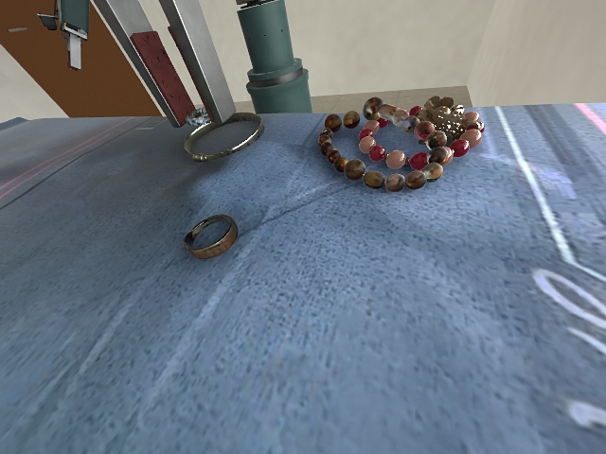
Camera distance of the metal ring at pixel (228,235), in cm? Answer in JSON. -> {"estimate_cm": 8.0}
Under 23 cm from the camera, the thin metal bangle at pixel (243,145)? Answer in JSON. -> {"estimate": true}
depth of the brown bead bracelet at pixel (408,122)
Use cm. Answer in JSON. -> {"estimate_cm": 9.5}
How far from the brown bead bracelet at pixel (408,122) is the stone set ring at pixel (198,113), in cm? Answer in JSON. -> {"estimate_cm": 12.0}
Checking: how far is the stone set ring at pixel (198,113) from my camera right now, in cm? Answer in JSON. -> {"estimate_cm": 13.0}
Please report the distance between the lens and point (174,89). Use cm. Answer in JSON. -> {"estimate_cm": 11.6}
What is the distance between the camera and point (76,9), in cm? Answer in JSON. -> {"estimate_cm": 47.0}
